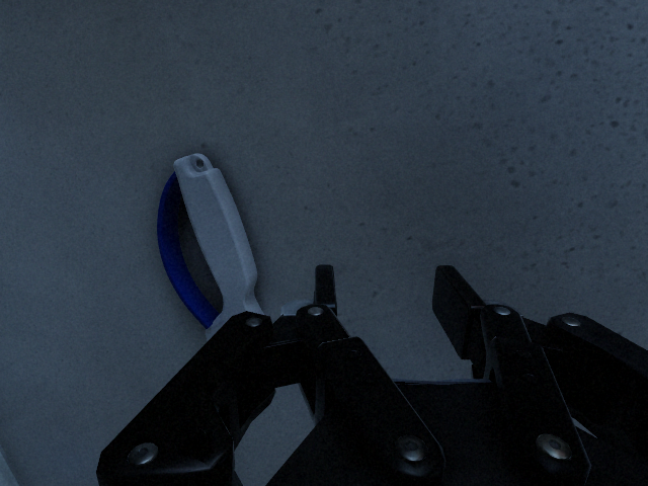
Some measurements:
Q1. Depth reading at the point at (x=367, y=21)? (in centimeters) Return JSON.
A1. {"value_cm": 21}

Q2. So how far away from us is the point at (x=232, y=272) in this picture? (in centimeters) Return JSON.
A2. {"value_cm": 26}

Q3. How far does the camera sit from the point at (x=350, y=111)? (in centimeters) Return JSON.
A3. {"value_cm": 23}

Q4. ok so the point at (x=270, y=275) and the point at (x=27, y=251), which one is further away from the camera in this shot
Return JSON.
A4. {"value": "point at (x=27, y=251)"}

